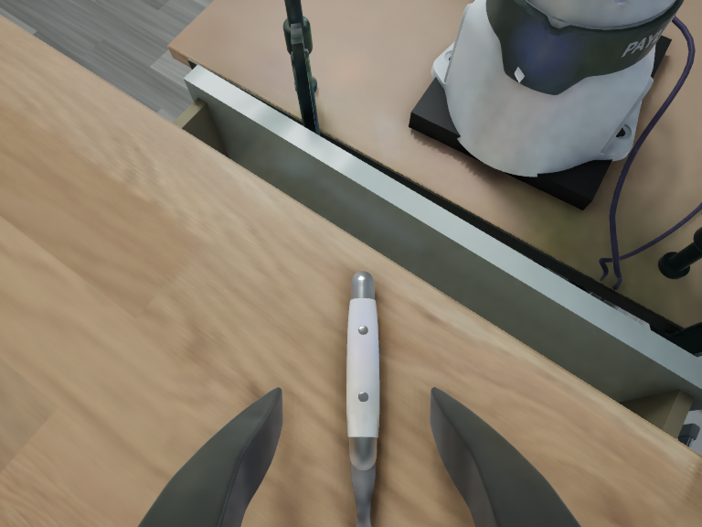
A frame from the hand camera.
Prompt: whats closer to the camera the point at (x=675, y=520) or the point at (x=221, y=466)
Response: point at (x=221, y=466)

Prompt: Work out how far the point at (x=503, y=408) is from the camera's viewpoint. In centimeters, please. Number only.
Response: 22.4

Prompt: Of the point at (x=696, y=221) and the point at (x=547, y=428), which lies nearer to the camera?
Response: point at (x=547, y=428)

Prompt: Looking at this photo, what's the depth of the point at (x=68, y=297)? In centimeters, please. Number only.
Response: 24.4

Prompt: How far apart are the point at (x=675, y=520) and the point at (x=221, y=466) in real space, point to point? In centimeters, please. Number only.
Response: 19.2

